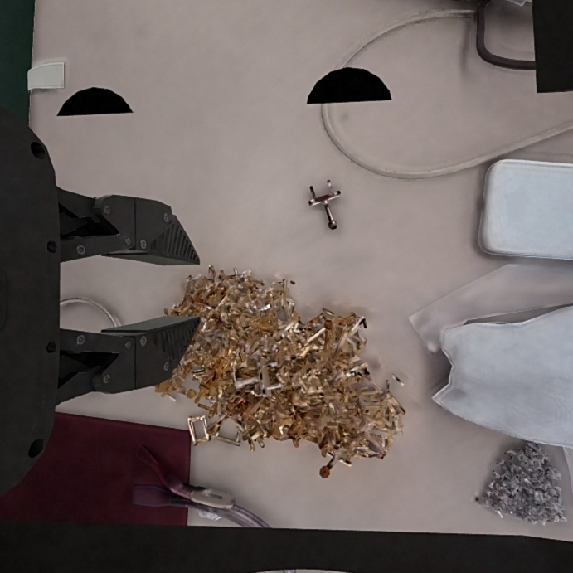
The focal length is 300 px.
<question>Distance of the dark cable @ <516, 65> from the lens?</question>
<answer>Roughly 21.5 centimetres.</answer>
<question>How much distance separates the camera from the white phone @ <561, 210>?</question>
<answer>Roughly 22.6 centimetres.</answer>
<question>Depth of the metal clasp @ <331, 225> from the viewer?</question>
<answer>Roughly 24.2 centimetres.</answer>
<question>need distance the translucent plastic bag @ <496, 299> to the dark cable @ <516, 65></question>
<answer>Roughly 17.0 centimetres.</answer>
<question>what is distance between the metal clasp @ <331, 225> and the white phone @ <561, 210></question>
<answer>Roughly 16.9 centimetres.</answer>
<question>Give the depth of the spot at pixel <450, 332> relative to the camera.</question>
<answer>Roughly 23.2 centimetres.</answer>
